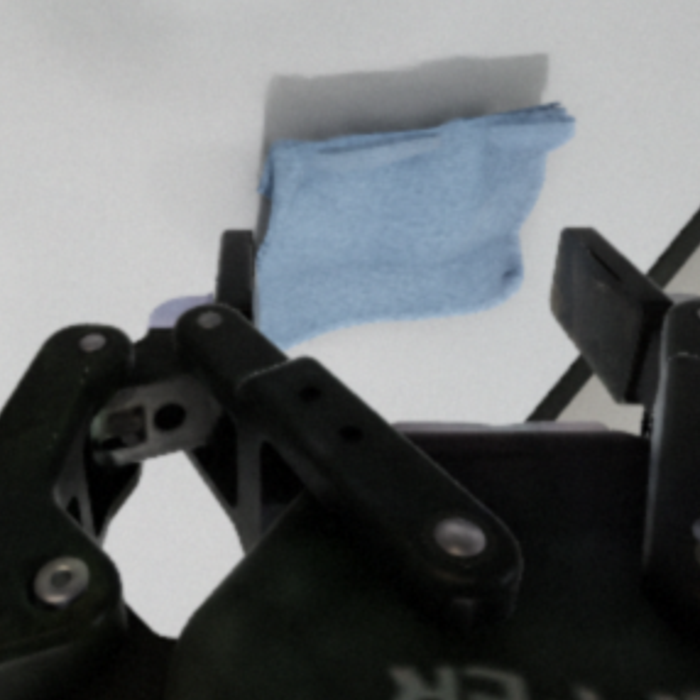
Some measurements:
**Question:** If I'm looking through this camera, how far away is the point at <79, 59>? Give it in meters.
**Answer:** ~0.24m

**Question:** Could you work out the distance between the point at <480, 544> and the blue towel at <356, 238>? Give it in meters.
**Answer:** ~0.26m

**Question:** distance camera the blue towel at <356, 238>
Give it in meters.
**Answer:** ~0.33m

